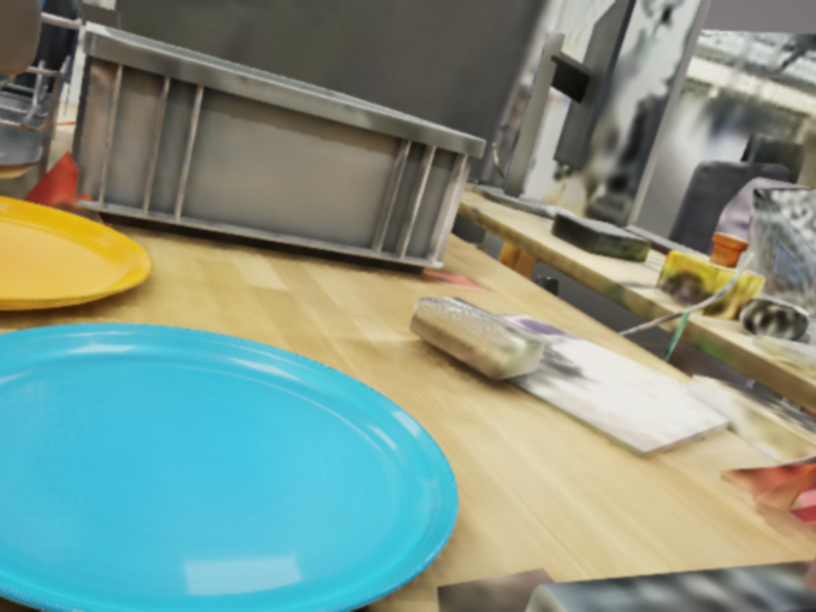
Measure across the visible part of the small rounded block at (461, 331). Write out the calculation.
Real span ~ 7.8 cm
Edges: (413, 310), (538, 366)
Apparent span = sqrt((538 - 413)**2 + (366 - 310)**2) = 137 px
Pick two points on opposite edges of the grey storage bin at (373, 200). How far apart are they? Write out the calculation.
Real span ~ 27.8 cm
Edges: (76, 116), (453, 222)
Apparent span = sqrt((453 - 76)**2 + (222 - 116)**2) = 392 px
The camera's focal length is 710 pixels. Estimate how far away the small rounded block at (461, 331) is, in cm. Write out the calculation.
Distance = focal length * real span / apparent span = 710 * 7.8 / 137 = 40.4 cm
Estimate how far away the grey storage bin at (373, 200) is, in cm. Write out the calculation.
Distance = focal length * real span / apparent span = 710 * 27.8 / 392 = 50.4 cm
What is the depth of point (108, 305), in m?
0.35
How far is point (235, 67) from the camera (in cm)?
81.8
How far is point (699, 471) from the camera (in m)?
0.35
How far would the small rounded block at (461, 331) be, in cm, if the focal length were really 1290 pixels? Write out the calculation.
Distance = focal length * real span / apparent span = 1290 * 7.8 / 137 = 73.4 cm
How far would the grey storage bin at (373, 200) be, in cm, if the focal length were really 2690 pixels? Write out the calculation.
Distance = focal length * real span / apparent span = 2690 * 27.8 / 392 = 190.8 cm
